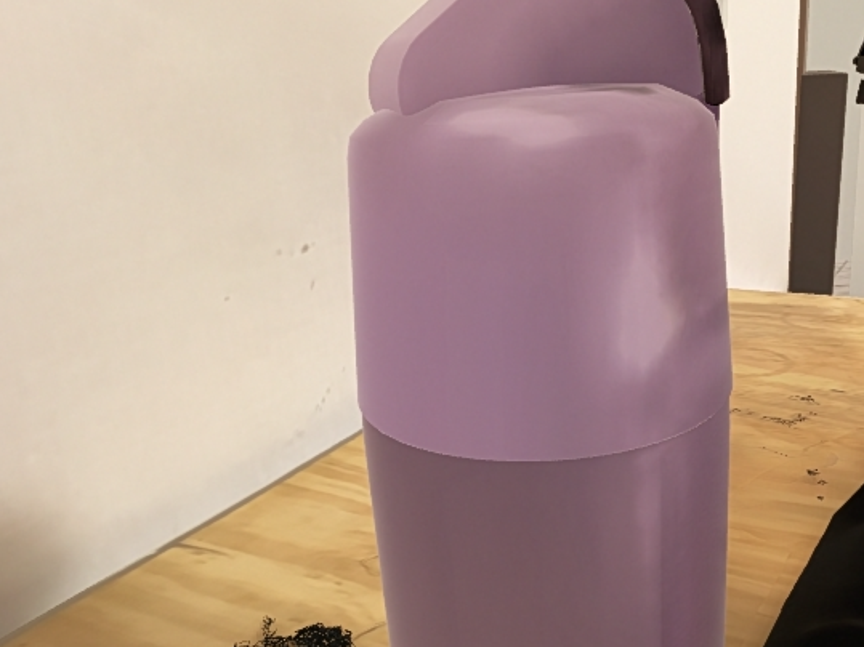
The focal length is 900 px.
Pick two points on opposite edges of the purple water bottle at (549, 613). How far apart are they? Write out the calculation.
Real span ≈ 6.3 cm
Endpoints: (386, 621), (726, 606)
Span in the image = √((726 - 386)² + (621 - 606)²) = 340 px
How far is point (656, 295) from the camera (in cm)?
13.7
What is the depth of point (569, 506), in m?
0.14
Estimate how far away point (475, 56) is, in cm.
13.9
